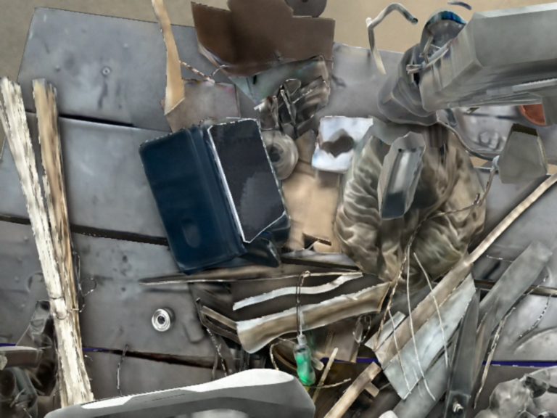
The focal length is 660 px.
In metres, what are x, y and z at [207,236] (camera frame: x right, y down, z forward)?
(-0.093, 0.036, 0.868)

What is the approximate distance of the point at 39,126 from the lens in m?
0.911

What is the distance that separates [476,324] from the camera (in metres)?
0.835

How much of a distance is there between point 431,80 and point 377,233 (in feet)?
1.357

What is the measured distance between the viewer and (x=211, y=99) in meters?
0.885

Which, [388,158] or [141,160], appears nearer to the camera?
[388,158]

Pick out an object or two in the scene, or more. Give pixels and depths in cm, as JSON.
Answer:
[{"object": "grey rectangular beam", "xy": [516, 55], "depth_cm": 33.4}, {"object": "brown cardboard", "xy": [258, 51], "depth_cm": 89.3}, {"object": "white box", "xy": [332, 156], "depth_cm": 88.5}, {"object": "dark blue case", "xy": [207, 188], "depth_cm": 85.7}]

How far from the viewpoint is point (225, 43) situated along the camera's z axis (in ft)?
2.901

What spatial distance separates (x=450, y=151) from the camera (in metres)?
0.883

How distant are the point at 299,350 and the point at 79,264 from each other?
1.040 feet

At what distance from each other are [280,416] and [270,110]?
1.369ft

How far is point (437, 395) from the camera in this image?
83.6 cm

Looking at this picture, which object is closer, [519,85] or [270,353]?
[519,85]

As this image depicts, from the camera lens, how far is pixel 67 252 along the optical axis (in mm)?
891

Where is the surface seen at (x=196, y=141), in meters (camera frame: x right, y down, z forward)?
(-0.105, -0.086, 0.849)

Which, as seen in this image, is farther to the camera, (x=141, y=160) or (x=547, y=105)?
(x=141, y=160)

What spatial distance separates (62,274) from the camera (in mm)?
875

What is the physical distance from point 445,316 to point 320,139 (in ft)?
0.935
